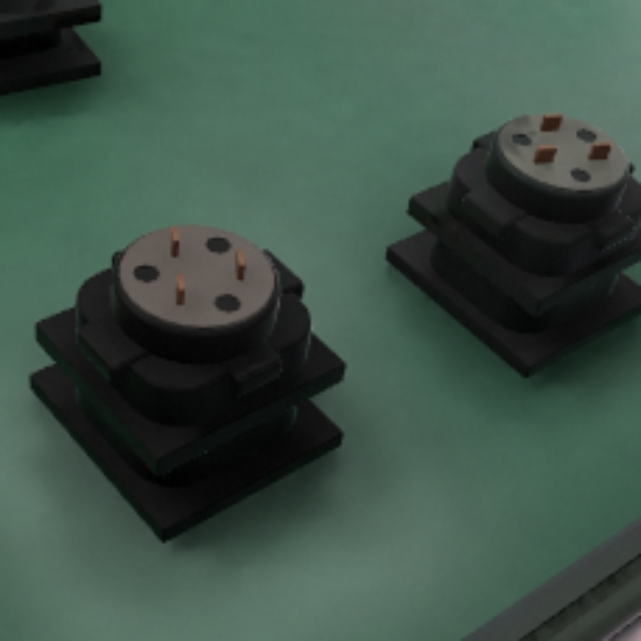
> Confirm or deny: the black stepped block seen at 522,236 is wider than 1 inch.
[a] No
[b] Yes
[b] Yes
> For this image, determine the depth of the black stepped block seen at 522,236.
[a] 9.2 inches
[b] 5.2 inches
[a] 9.2 inches
